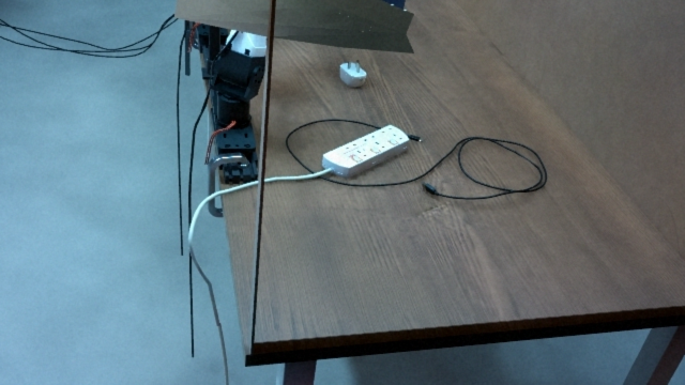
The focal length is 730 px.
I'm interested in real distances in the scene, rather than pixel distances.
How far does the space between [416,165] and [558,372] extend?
3.218 ft

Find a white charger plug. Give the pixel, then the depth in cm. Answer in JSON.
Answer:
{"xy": [352, 72], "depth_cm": 168.6}

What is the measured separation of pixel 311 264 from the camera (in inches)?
46.42

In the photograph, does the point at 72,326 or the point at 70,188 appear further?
the point at 70,188

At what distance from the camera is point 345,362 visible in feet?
6.681

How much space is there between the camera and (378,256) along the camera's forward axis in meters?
1.215

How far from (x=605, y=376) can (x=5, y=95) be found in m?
2.491

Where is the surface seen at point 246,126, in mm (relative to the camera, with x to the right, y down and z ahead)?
(-186, -127, 1407)

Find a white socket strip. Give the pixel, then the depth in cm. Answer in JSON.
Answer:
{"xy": [368, 153], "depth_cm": 142.2}

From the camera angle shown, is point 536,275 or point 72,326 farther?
point 72,326

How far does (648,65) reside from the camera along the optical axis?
139.3cm

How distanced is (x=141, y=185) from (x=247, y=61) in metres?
1.385

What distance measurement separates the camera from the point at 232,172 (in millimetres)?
1328

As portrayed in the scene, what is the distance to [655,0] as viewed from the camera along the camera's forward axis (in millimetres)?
1371

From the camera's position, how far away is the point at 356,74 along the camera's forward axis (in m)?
1.679

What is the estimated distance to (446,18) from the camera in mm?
2116

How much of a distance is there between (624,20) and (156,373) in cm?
142.4

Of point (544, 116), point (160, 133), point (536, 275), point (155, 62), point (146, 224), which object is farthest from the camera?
point (155, 62)

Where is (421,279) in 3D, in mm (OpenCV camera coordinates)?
(128, 142, 1180)
